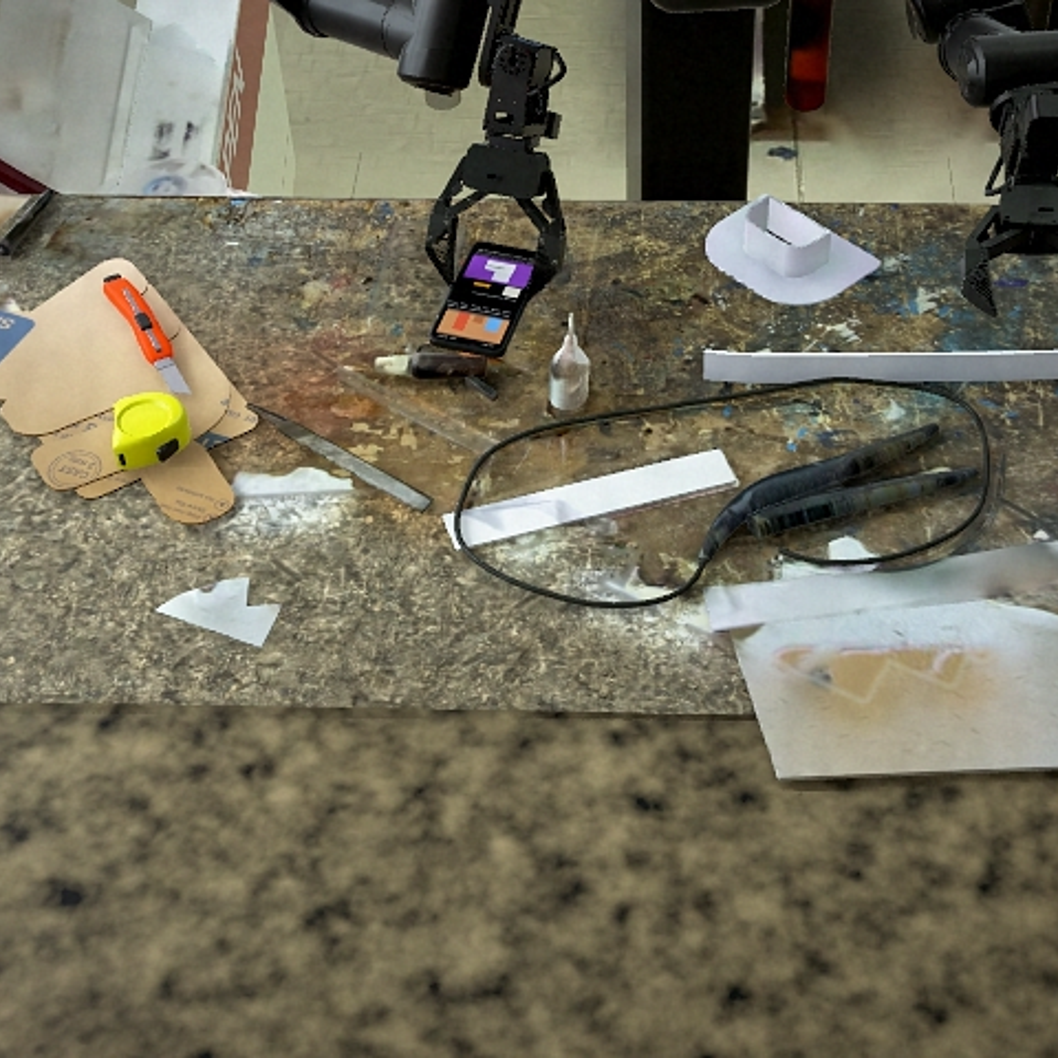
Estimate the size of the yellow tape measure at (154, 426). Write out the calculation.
Physical span ≈ 7.6 cm
Edges: (112, 437), (187, 419)
Span in the image = √((187 − 112)² + (437 − 419)²) = 77 px
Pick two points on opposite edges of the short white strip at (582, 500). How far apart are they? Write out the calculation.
Physical span ≈ 28.2 cm
Edges: (460, 530), (728, 465)
Span in the image = √((728 − 460)² + (530 − 465)²) = 276 px
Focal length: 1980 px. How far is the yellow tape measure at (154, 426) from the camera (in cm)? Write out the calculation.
Depth = focal length × physical span ÷ span in the image = 1980 × 7.6 ÷ 77 = 195.4 cm
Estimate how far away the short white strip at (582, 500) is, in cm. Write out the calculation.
Depth = focal length × physical span ÷ span in the image = 1980 × 28.2 ÷ 276 = 202.3 cm
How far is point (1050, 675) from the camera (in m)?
1.829
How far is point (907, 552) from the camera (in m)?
1.930
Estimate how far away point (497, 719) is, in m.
1.809
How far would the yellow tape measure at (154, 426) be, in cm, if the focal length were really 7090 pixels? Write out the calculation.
Depth = focal length × physical span ÷ span in the image = 7090 × 7.6 ÷ 77 = 699.8 cm
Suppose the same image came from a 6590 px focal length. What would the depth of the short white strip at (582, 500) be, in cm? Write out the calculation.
Depth = focal length × physical span ÷ span in the image = 6590 × 28.2 ÷ 276 = 673.3 cm
